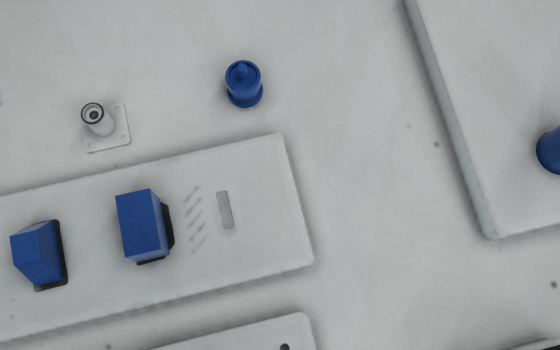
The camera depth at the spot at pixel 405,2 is 227 millimetres.
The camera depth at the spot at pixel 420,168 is 213 millimetres.
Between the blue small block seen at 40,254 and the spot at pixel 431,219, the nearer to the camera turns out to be the blue small block seen at 40,254.
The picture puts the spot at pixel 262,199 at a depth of 200 millimetres.
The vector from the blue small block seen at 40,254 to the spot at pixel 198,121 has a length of 76 millimetres.
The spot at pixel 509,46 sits 211 millimetres from the camera.
